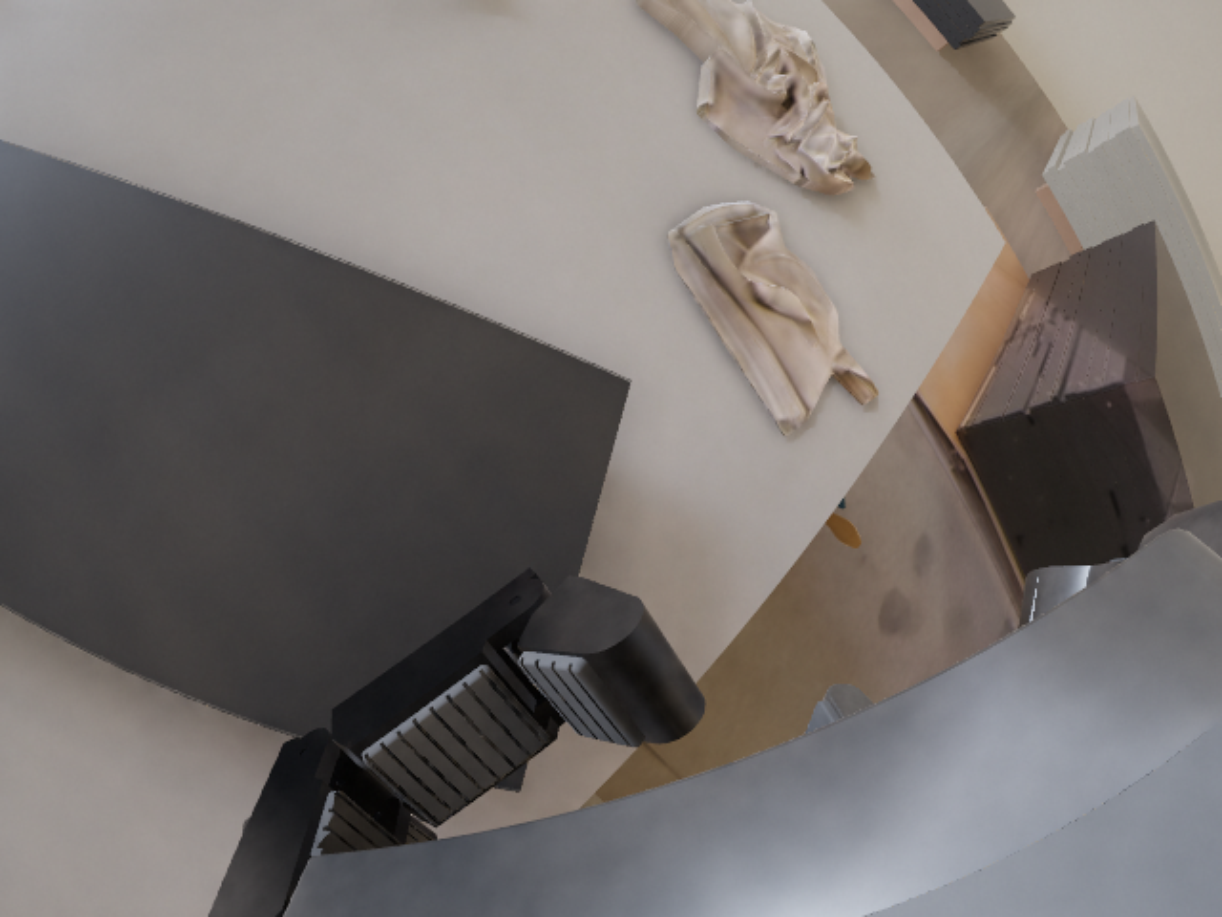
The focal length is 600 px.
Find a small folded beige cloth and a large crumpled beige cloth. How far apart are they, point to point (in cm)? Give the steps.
Small folded beige cloth: at (789, 321), depth ≈ 36.4 cm
Large crumpled beige cloth: at (760, 104), depth ≈ 39.6 cm
Difference across the image ≈ 18.5 cm
Depth difference = 39.6 - 36.4 = 3.2 cm
Total distance = √(difference across the image² + depth difference²) = √(18.5² + 3.2²) = 18.8 cm
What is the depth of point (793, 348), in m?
0.362
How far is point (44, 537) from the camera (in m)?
0.147
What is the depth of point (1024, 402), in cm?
138.8
